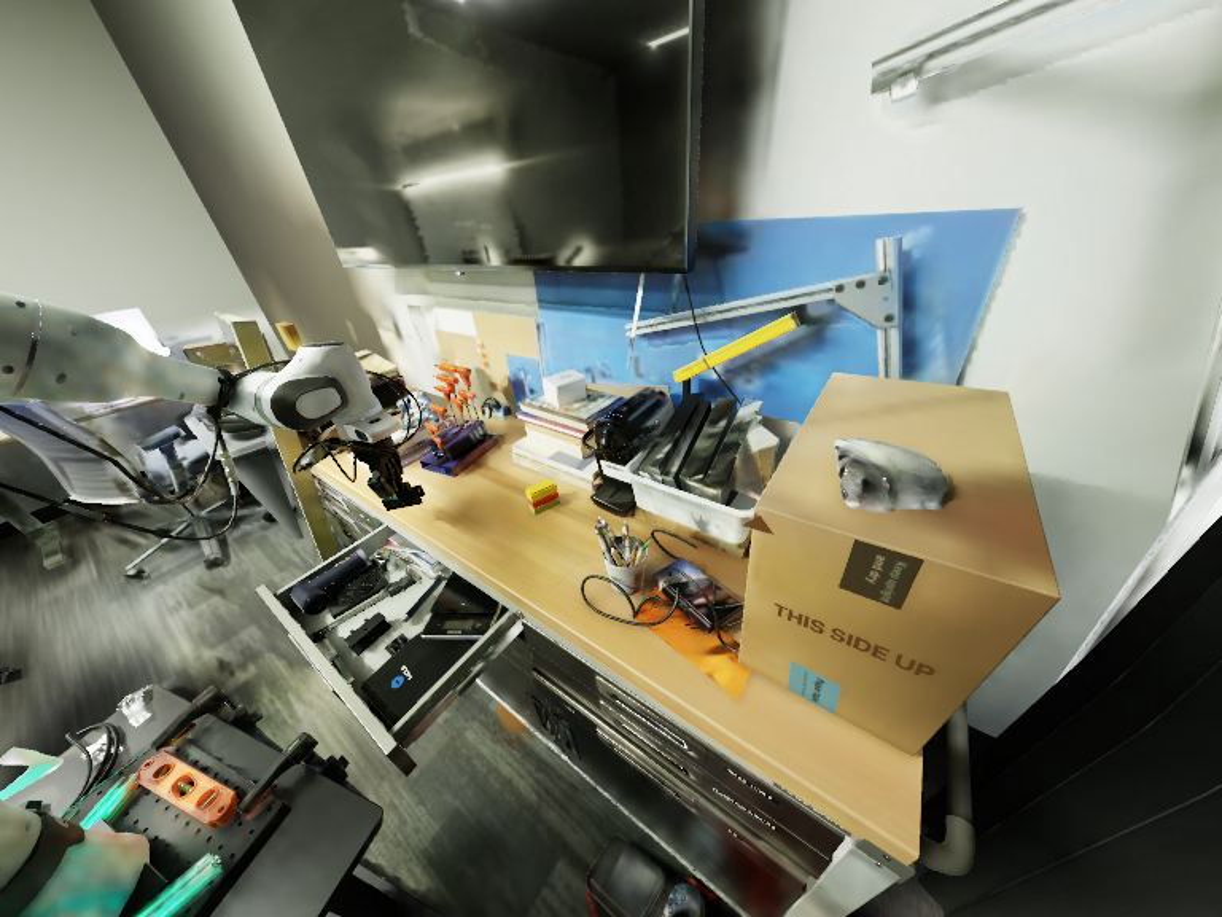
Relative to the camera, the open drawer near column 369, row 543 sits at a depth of 102 cm.
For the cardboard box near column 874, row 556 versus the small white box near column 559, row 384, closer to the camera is the cardboard box.
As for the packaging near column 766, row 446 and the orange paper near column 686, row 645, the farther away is the packaging.
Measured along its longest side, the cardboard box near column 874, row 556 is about 50 cm.
